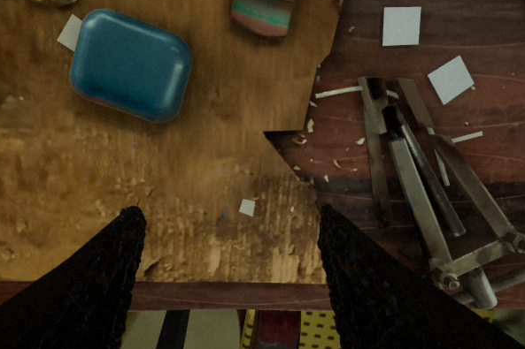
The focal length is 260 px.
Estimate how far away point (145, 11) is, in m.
0.137
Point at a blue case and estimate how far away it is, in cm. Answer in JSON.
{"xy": [155, 71], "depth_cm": 12.2}
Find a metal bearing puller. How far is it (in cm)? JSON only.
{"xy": [456, 239], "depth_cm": 14.9}
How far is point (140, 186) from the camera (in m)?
0.150
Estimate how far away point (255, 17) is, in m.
0.131
